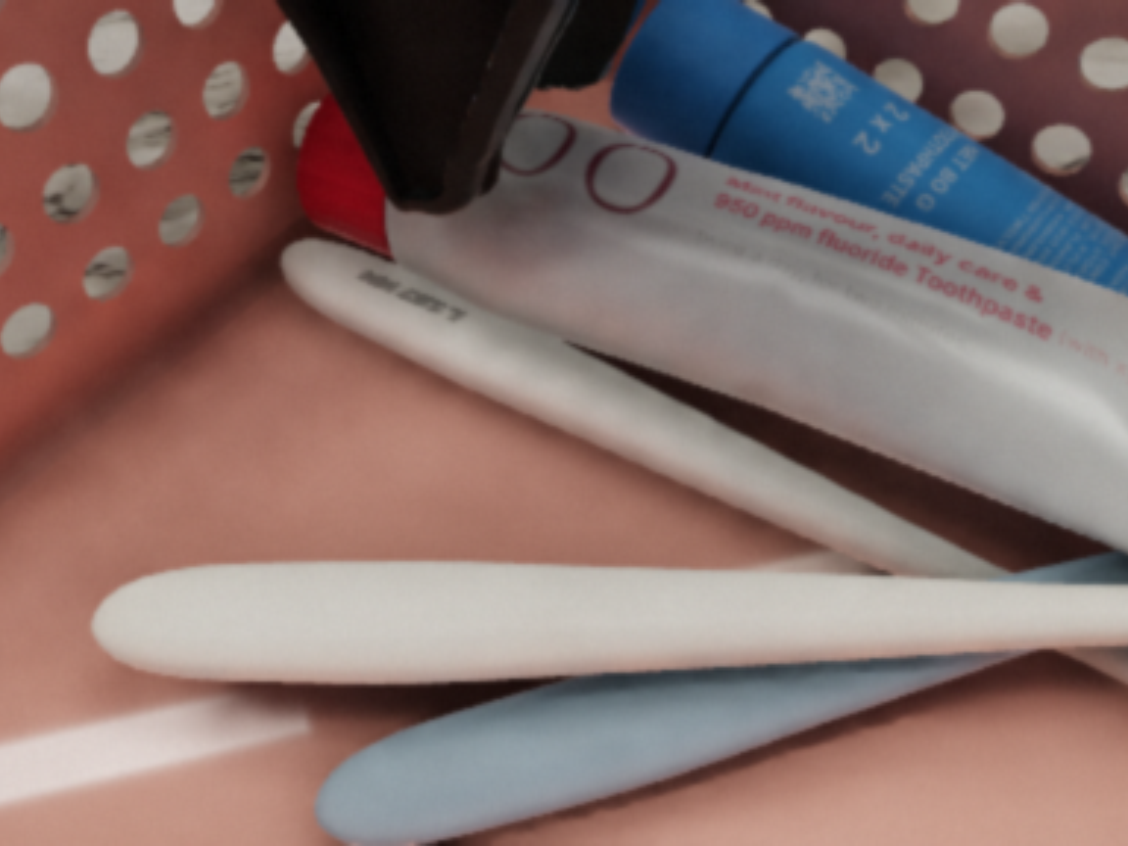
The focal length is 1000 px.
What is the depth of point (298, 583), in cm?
12.1
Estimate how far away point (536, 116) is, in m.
0.158
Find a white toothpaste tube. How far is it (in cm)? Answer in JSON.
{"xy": [976, 342], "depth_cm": 12.8}
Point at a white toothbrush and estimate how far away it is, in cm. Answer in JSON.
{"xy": [691, 621], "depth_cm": 11.6}
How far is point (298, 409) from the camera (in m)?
0.167
